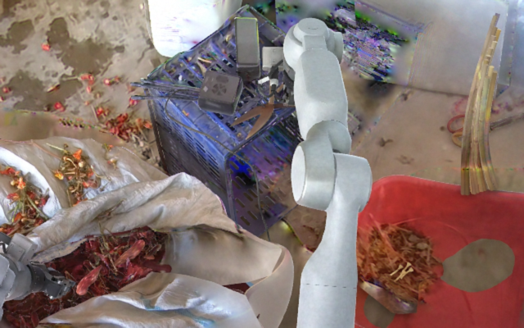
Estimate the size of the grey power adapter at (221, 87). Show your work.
Real size ≈ 8.6 cm
Opposite edges: (216, 113), (224, 73)
Size in pixels = √((224 - 216)² + (113 - 73)²) = 41 px
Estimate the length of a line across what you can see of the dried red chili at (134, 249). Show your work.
Real size ≈ 6.9 cm
Opposite edges: (118, 264), (144, 241)
Size in pixels = √((144 - 118)² + (264 - 241)²) = 35 px
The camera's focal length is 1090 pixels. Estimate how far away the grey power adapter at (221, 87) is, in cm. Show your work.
Distance = focal length · real size / size in pixels = 1090 · 8.6 / 41 = 228.6 cm
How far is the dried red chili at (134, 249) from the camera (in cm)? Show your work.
Distance = focal length · real size / size in pixels = 1090 · 6.9 / 35 = 214.9 cm
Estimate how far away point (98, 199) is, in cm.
219.7
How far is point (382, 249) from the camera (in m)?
2.59
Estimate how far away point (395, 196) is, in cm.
259.2
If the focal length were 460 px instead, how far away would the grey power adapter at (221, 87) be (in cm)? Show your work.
Distance = focal length · real size / size in pixels = 460 · 8.6 / 41 = 96.5 cm
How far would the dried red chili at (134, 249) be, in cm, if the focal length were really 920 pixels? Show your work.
Distance = focal length · real size / size in pixels = 920 · 6.9 / 35 = 181.4 cm
